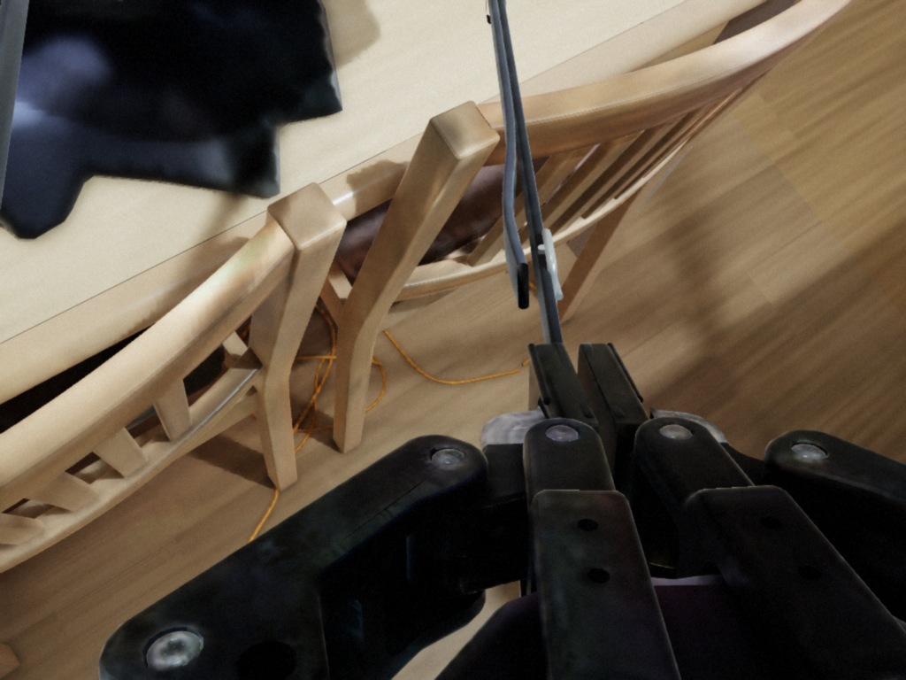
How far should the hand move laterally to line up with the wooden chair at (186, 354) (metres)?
left: 0.150 m
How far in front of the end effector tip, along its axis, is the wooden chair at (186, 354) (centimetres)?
~22.5 cm
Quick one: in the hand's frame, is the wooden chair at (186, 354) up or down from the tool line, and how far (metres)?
down: 0.086 m
